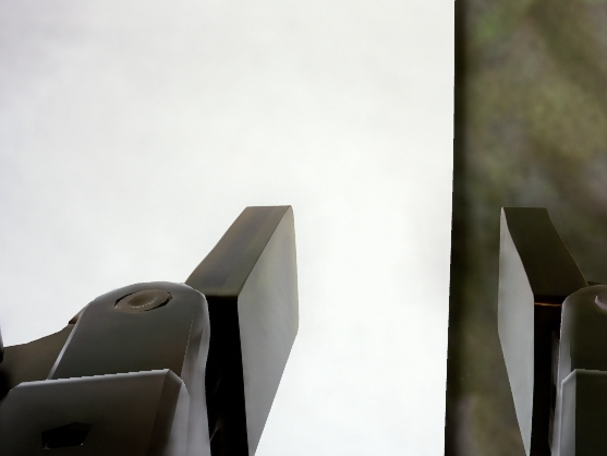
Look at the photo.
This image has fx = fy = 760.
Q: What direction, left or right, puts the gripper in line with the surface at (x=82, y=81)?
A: Left
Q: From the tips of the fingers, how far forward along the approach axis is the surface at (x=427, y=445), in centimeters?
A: Roughly 1.6 centimeters
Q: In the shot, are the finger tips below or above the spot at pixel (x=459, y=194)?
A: Below
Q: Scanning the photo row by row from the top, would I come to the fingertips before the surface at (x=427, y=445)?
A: Yes
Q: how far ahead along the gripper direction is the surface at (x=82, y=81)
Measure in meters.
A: Roughly 0.038 meters
